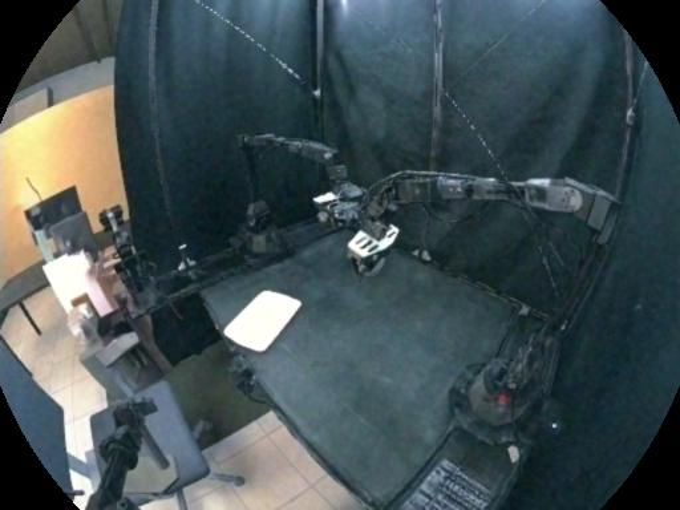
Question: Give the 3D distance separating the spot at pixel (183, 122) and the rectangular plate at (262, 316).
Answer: 77.7 cm

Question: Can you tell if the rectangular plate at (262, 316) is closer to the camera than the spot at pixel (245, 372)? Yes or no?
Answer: No

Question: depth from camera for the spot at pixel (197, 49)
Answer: 60.8 cm

